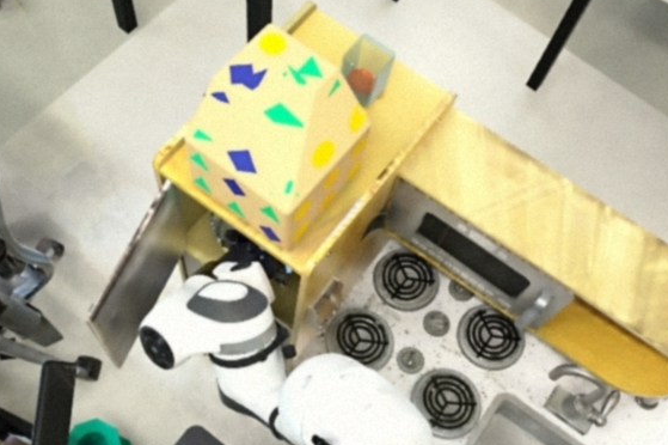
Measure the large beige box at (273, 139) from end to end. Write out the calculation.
True size: about 24.1 cm
Edges: (225, 206), (329, 62)
Size in the image = sqrt((329 - 225)^2 + (206 - 62)^2) = 178 px
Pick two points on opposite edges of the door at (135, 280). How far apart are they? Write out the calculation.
True size: about 25.1 cm
Edges: (101, 345), (179, 201)
Size in the image = sqrt((179 - 101)^2 + (345 - 201)^2) = 164 px
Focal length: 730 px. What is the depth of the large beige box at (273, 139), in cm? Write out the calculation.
Distance from the camera = focal length * true size / size in the image = 730 * 24.1 / 178 = 98.8 cm
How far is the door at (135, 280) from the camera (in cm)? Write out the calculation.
Distance from the camera = focal length * true size / size in the image = 730 * 25.1 / 164 = 111.7 cm
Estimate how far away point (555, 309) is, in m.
1.12
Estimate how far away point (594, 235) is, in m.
1.08
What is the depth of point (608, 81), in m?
2.41
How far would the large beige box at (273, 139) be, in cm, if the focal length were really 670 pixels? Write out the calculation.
Distance from the camera = focal length * true size / size in the image = 670 * 24.1 / 178 = 90.7 cm
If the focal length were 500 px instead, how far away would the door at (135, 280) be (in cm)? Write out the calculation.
Distance from the camera = focal length * true size / size in the image = 500 * 25.1 / 164 = 76.5 cm
